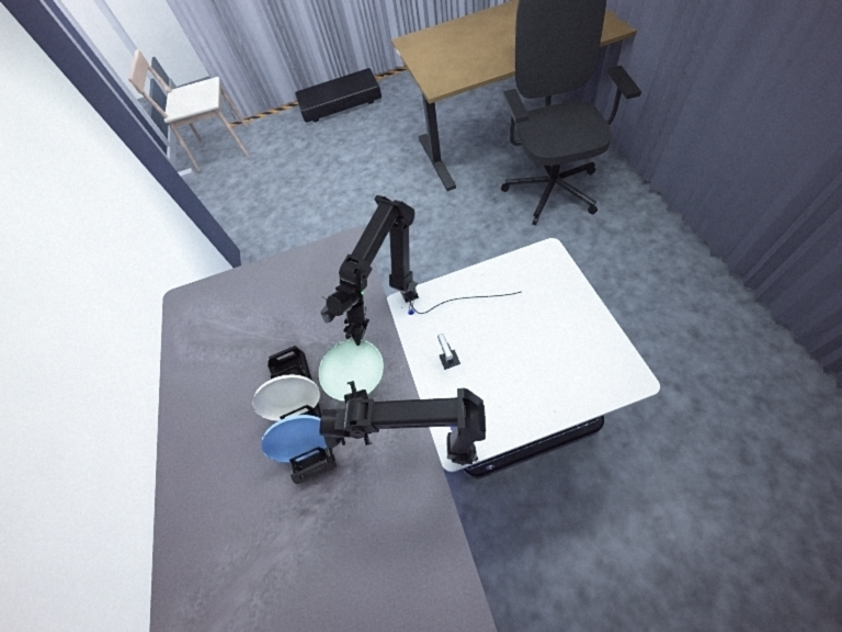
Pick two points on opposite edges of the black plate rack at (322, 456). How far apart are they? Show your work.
Physical span: about 13.2 cm
Edges: (292, 472), (333, 454)
Apparent span = sqrt((333 - 292)^2 + (472 - 454)^2) = 45 px
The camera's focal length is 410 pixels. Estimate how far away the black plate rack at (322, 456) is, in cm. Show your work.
Distance = focal length * physical span / apparent span = 410 * 13.2 / 45 = 120.3 cm
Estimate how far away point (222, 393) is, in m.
1.44
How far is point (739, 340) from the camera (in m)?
2.05
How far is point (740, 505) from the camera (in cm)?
170.1
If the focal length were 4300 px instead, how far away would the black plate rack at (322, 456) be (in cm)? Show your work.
Distance = focal length * physical span / apparent span = 4300 * 13.2 / 45 = 1261.3 cm
